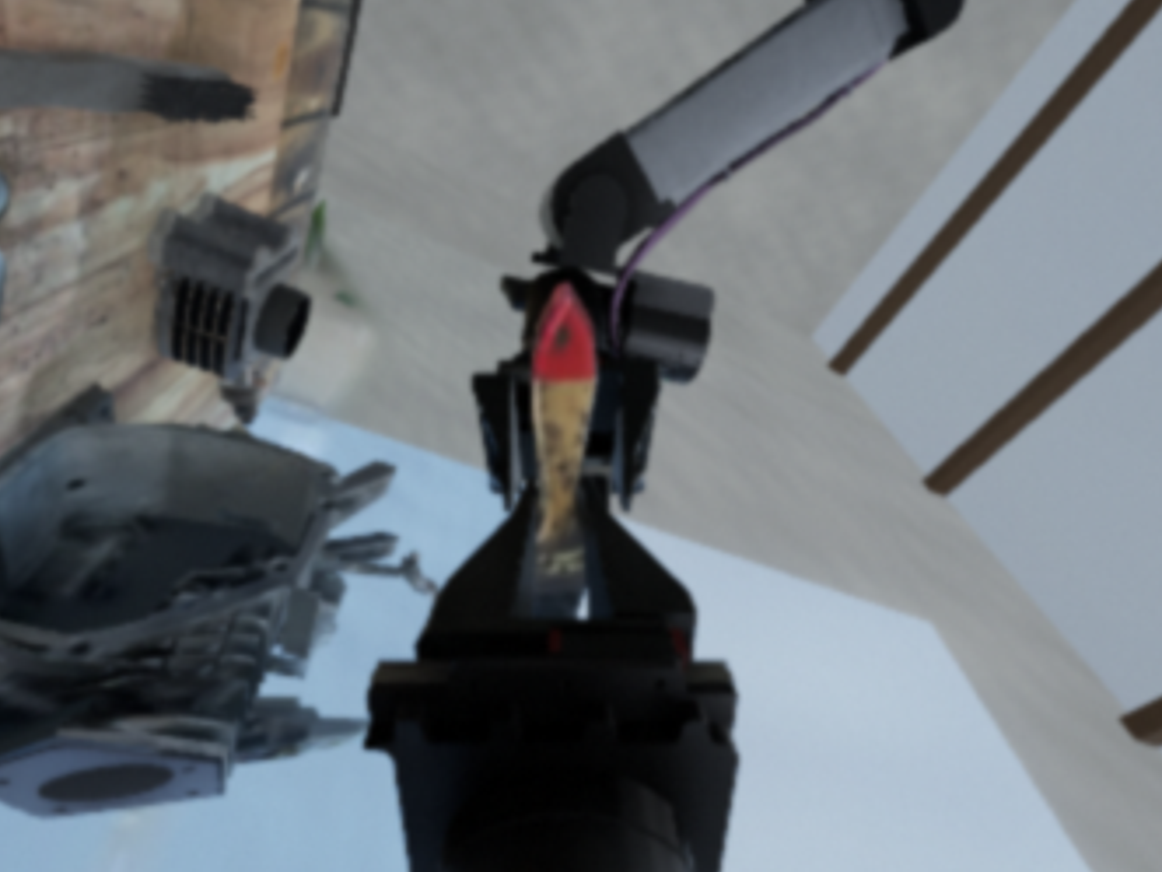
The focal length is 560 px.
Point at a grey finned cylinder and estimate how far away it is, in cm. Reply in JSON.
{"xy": [208, 278], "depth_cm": 40.0}
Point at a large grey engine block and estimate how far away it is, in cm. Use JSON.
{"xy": [148, 537], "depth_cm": 40.8}
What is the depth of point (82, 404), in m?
0.371
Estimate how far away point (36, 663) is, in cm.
26.2
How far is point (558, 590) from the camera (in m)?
0.233
